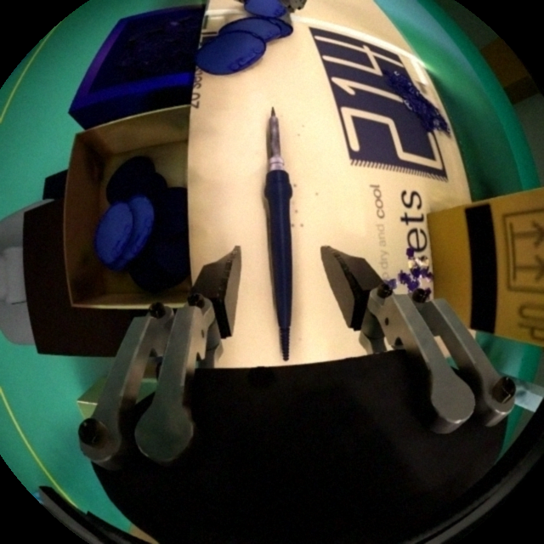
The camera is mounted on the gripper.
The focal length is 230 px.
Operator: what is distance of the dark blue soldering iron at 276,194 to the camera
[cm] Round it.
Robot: Around 16cm.
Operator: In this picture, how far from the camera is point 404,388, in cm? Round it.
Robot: Around 4cm.
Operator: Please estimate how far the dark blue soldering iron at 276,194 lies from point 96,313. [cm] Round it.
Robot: Around 49cm.
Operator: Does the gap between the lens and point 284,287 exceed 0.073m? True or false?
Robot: True.
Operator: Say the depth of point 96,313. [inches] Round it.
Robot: Around 16in.
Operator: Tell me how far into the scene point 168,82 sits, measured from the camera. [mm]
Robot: Around 432mm.
